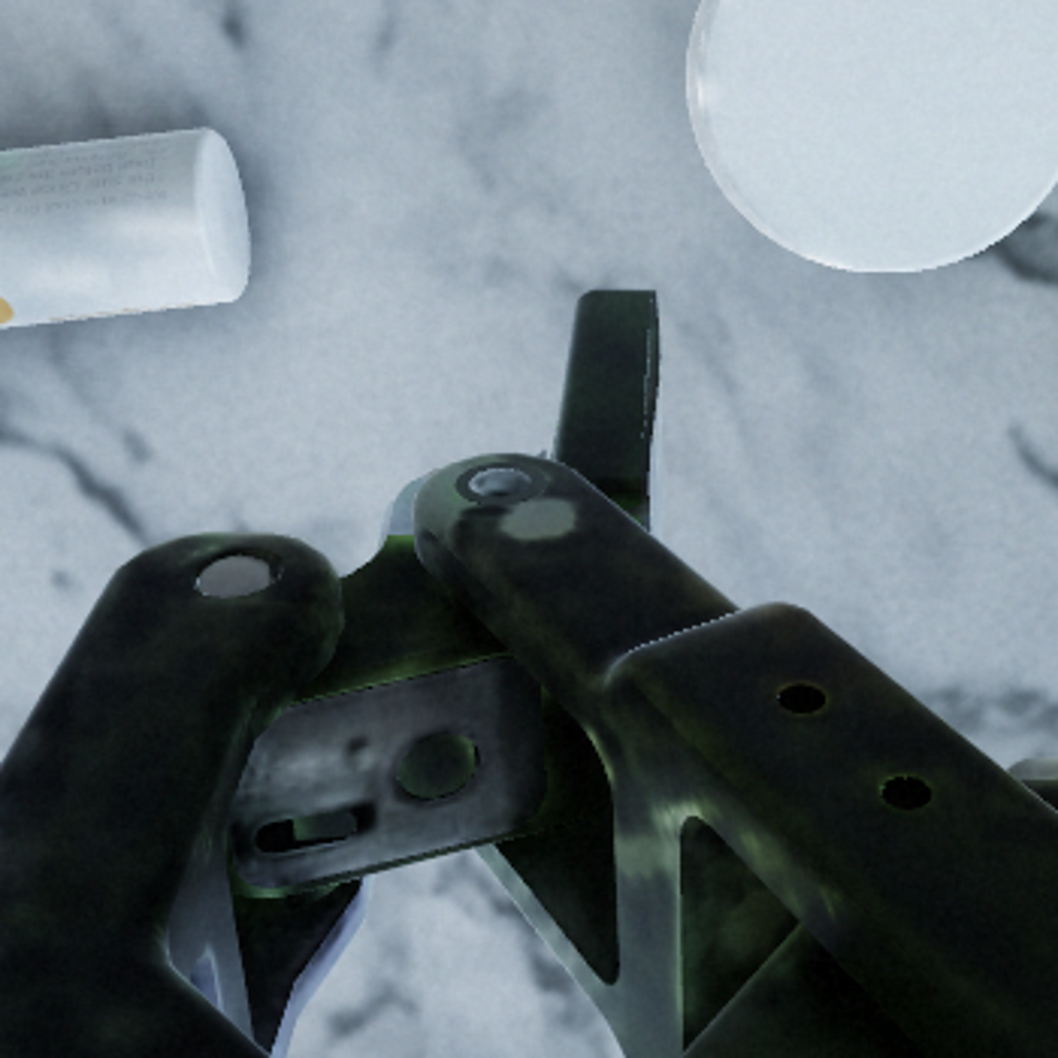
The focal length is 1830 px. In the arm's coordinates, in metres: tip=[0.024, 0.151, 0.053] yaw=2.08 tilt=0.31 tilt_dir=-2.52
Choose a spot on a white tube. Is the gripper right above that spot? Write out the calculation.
White tube: pixel (182, 191)
Spot straight below the gripper: (903, 227)
Error right in the picture ≈ -0.116 m
Error up in the picture ≈ 0.008 m
Picture right, in the arm's axes = (cos(yaw), sin(yaw)) = (cos(2.08), sin(2.08)) = (-0.487, 0.873)
Picture up, in the arm's axes = (-sin(yaw), cos(yaw)) = (-0.873, -0.487)
Move = error right × picture right + error up × picture up = -0.116 × (-0.487, 0.873) + 0.008 × (-0.873, -0.487) = (0.050, -0.105) m
Target = tip + move = (0.024, 0.151) + (0.050, -0.105) = (0.074, 0.046) m
Length of the move = √(0.050² + (-0.105)²) = 0.116 m
Lined up (within 0.02 m)? 0.116 ≥ 0.02, so no
